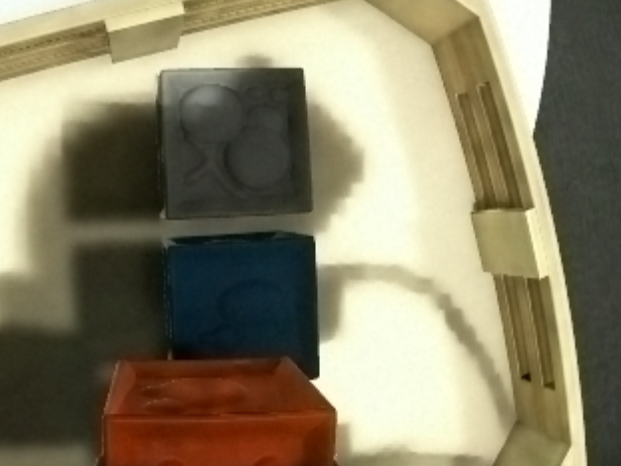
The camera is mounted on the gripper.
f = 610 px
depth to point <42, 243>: 9.8 inches.
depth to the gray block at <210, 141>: 8.4 inches.
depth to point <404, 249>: 11.6 inches.
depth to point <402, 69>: 11.5 inches.
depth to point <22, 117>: 9.6 inches.
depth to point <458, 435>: 12.1 inches.
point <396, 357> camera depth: 11.6 inches.
